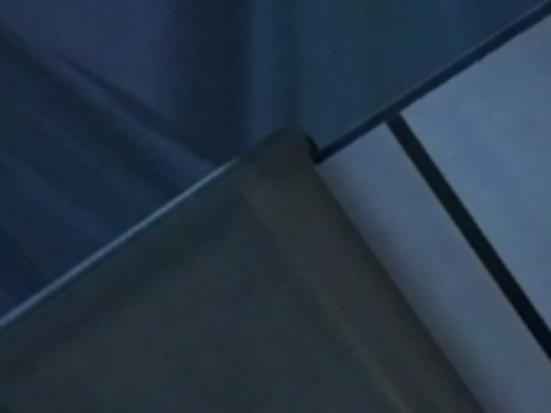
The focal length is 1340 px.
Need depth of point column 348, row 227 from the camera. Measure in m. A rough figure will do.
0.20
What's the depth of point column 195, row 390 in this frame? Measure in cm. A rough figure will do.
20
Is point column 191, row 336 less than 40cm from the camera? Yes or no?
Yes
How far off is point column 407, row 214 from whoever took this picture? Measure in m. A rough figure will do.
0.20
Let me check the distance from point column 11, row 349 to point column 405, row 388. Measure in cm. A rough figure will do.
6
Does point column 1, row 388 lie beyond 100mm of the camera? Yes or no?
Yes
